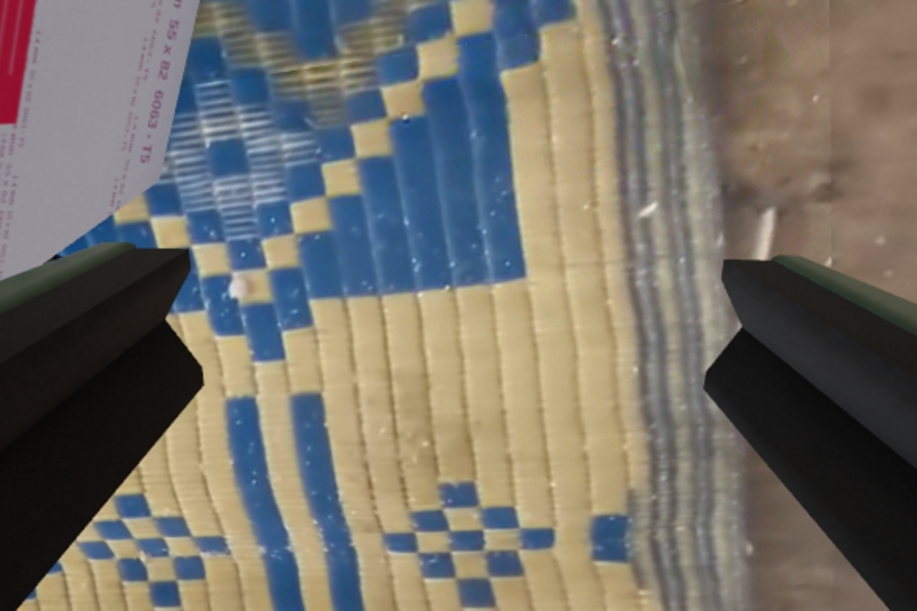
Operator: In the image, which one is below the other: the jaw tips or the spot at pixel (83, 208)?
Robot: The jaw tips
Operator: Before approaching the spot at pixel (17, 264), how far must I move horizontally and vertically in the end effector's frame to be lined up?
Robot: 7.7 inches left and 1.7 inches down
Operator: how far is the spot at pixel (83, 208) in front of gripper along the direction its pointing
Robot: 7.3 inches
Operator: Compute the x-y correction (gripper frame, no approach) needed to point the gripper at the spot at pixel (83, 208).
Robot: 6.9 inches left and 0.8 inches down
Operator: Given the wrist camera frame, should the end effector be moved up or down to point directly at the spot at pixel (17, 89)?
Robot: Up
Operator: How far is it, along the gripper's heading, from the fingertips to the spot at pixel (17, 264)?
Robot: 6.6 inches
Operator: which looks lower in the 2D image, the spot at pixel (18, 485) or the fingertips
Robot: The spot at pixel (18, 485)
